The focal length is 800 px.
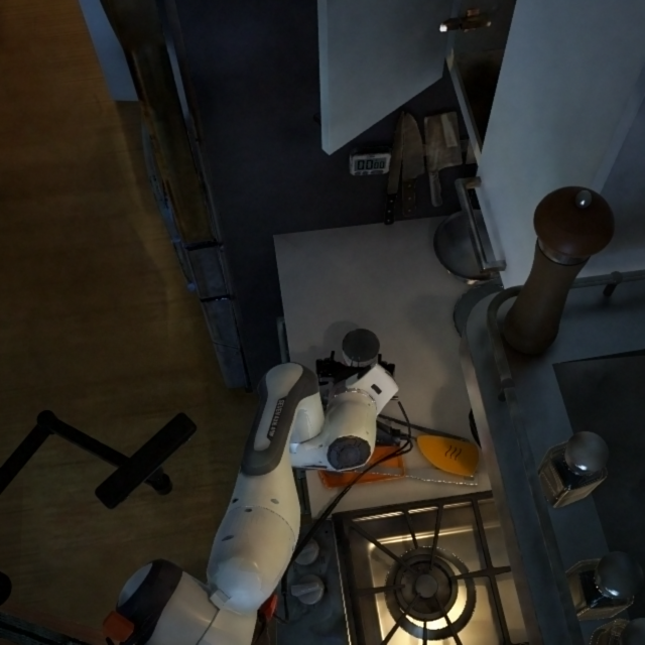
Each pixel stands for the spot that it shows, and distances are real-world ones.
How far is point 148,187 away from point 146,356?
0.721 meters

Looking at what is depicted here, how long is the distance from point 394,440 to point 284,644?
0.414 metres

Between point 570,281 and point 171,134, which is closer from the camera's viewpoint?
point 570,281

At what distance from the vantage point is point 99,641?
4.753ft

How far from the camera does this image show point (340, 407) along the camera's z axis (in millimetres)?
1339

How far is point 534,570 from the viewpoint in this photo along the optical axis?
0.702 m

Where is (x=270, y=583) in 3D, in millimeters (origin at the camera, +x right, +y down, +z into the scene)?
(-68, 339, 1047)

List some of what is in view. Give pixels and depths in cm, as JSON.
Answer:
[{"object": "cleaver", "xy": [445, 150], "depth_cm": 165.3}, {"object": "open cabinet door", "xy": [365, 76], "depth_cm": 124.4}, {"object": "yellow spatula", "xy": [444, 452], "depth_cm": 157.8}, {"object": "glass shaker", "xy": [575, 472], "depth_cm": 66.5}, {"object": "pepper mill", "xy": [537, 296], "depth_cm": 72.9}]

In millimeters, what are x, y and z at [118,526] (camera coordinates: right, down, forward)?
(-622, 622, 2449)

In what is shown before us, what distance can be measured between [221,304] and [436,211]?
0.643 m

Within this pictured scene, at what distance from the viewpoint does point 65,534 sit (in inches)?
96.07

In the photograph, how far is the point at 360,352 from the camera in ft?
5.225

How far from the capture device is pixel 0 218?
3.018m

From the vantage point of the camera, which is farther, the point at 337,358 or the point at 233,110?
the point at 337,358

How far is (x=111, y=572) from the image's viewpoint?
238.3 cm

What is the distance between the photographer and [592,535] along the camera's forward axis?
2.348 feet

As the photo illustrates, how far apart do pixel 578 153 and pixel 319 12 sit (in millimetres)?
438

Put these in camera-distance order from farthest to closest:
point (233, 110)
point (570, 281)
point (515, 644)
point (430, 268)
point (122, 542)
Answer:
1. point (122, 542)
2. point (430, 268)
3. point (233, 110)
4. point (515, 644)
5. point (570, 281)
